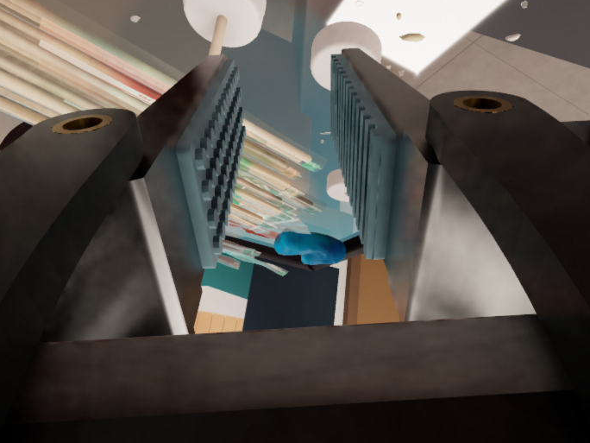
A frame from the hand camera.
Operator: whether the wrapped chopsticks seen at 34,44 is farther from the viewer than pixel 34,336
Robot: Yes.
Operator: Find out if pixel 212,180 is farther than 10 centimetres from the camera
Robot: No.
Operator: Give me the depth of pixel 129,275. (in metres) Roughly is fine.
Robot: About 0.05 metres from the camera.
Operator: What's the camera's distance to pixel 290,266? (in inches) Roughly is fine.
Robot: I'd estimate 19 inches.
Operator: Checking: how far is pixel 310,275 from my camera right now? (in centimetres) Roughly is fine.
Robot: It's 50 centimetres away.
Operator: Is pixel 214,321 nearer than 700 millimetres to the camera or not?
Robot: Yes.
